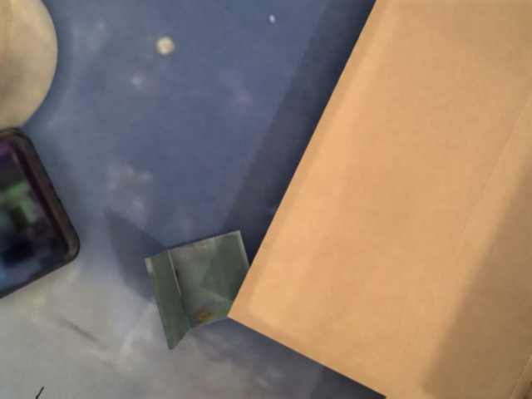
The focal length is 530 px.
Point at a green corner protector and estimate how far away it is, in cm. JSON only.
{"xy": [206, 293], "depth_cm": 29.0}
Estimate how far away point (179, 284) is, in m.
0.291
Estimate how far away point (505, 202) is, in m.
0.255
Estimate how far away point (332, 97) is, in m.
0.265
